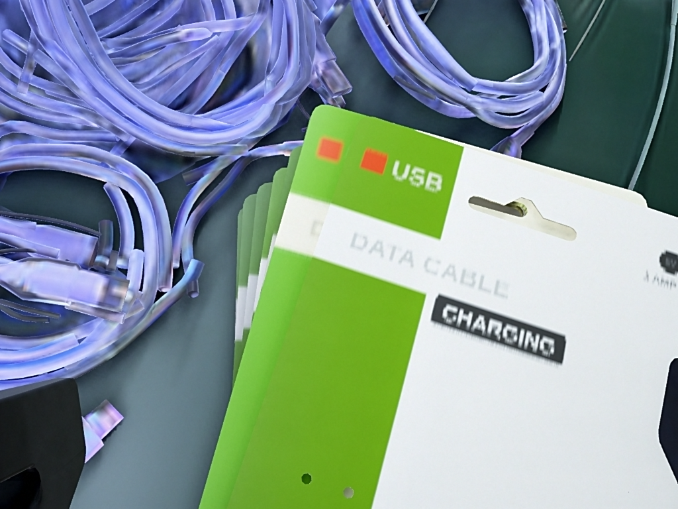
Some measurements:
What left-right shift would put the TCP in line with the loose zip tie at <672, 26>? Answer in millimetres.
Right: 121 mm.
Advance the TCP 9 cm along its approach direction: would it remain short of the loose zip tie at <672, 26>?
Yes.
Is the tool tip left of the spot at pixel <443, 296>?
Yes.
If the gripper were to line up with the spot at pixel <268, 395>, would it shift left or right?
Left.
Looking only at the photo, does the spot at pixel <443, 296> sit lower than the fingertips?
No.
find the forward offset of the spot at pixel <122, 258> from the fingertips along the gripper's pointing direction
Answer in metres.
~0.085 m.
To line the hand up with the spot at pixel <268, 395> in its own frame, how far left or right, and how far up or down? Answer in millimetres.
Left: 22 mm and down: 27 mm.
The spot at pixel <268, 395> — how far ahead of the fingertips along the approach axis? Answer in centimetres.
~4.9 cm.
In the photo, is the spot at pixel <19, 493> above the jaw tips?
No.
